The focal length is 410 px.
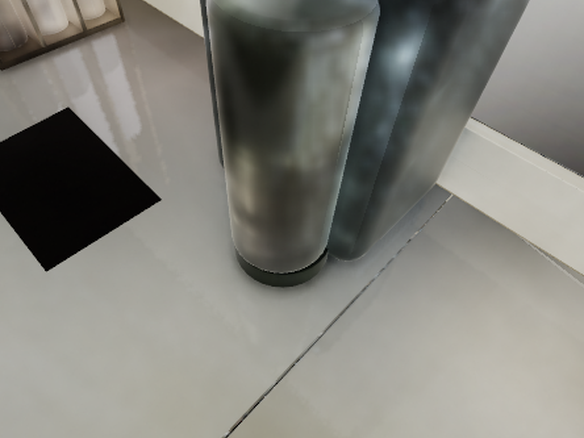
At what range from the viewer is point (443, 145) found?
433 mm

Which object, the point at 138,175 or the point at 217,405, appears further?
the point at 138,175

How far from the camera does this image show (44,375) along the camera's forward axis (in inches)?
15.50

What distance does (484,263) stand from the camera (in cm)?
50.1

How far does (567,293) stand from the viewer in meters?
0.48

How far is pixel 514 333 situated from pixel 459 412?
4.47 inches

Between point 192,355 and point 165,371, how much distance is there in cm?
3.0

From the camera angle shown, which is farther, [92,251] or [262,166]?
[92,251]

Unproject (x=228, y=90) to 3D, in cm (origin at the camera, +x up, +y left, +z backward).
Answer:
(8.5, 4.2, -27.1)

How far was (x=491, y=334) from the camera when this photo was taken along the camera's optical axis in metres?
0.45

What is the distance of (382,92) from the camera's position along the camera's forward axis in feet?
0.94

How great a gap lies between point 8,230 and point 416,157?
0.47 metres

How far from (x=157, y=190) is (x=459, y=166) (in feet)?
1.29

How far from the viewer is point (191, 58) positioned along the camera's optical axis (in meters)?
0.72

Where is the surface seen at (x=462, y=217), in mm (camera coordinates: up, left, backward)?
(2, -222, -541)

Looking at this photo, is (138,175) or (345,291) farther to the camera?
(138,175)

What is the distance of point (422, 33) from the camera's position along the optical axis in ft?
0.82
